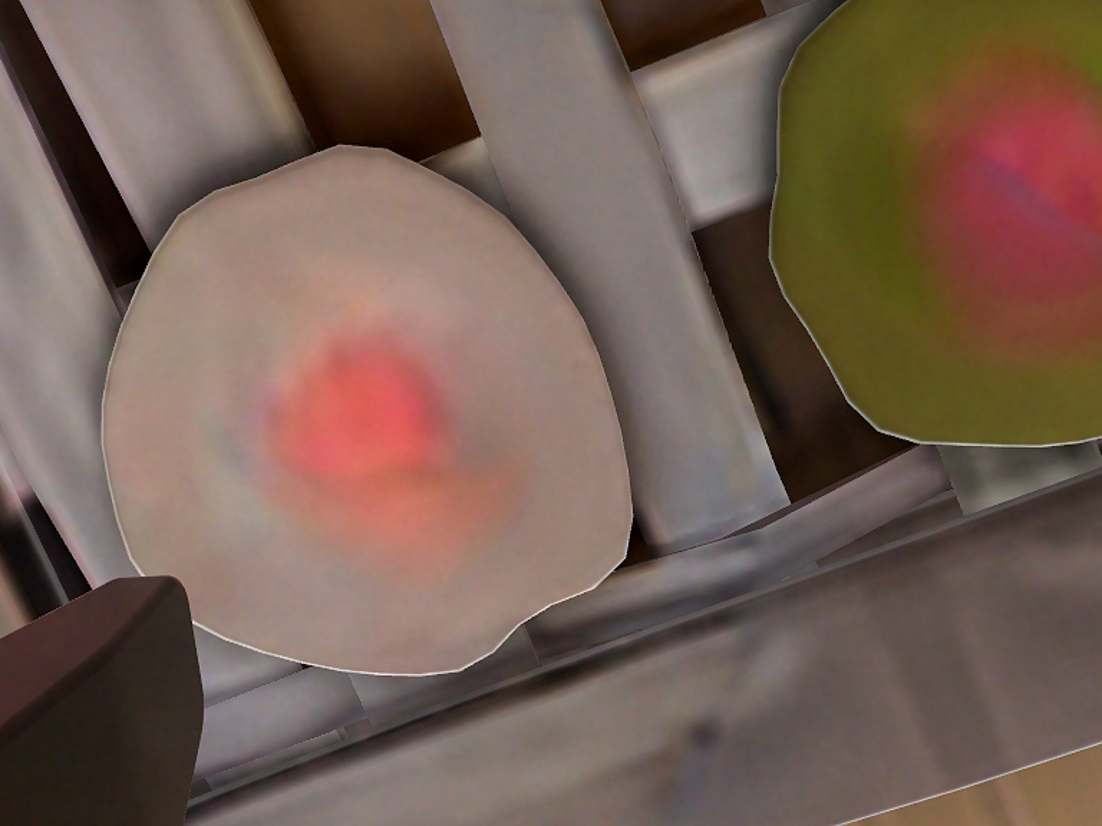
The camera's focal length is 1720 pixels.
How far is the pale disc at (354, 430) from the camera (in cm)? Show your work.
True size ≈ 6.5 cm
Opposite edges: (259, 176), (445, 673)
Apparent size = √((445 - 259)² + (673 - 176)²) = 531 px
Distance from the camera = focal length · true size / apparent size = 1720 · 6.5 / 531 = 21.1 cm
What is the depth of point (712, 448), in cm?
21.0
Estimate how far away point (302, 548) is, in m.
0.211
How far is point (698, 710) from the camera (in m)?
0.211
